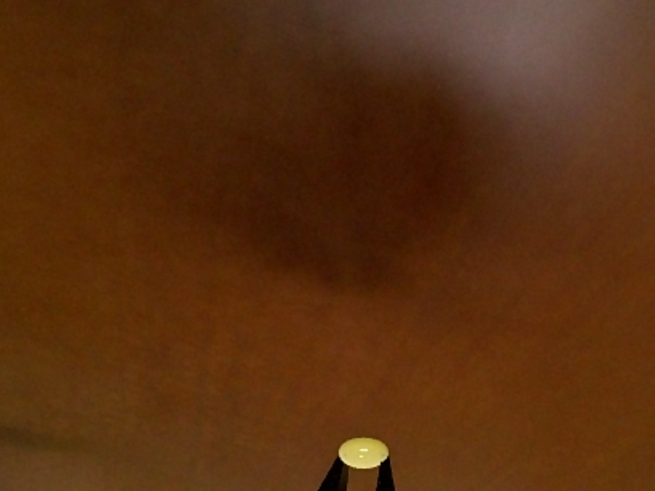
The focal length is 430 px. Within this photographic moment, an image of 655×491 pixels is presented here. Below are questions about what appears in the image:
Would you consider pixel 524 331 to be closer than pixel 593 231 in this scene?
No

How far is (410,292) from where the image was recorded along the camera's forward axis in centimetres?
12.9

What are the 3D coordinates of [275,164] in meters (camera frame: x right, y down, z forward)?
(-0.011, -0.020, 0.110)

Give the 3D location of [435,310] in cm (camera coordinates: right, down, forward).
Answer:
(3.5, 2.0, 13.2)

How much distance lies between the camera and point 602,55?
0.252 ft

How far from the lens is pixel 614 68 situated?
78 mm

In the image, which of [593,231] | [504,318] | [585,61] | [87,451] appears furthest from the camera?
[87,451]

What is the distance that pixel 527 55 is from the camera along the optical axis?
0.264ft

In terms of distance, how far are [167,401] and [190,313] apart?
0.06 metres

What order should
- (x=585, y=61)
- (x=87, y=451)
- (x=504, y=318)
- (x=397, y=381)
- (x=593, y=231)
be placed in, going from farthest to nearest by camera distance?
(x=87, y=451)
(x=397, y=381)
(x=504, y=318)
(x=593, y=231)
(x=585, y=61)

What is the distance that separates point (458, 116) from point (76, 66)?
0.08 meters

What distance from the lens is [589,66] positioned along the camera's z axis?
0.258 feet

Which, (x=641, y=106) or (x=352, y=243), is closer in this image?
(x=641, y=106)

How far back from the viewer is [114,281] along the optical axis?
0.15 metres

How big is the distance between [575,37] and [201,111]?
0.270 feet

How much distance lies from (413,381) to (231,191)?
9.3cm

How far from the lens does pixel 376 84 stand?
0.09m

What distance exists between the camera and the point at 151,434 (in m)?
0.20

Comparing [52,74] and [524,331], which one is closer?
[52,74]

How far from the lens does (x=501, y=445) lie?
176mm

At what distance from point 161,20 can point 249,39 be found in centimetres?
1.7

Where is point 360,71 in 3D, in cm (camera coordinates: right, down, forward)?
(0.8, -3.7, 9.1)

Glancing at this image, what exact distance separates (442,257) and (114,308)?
0.342 feet
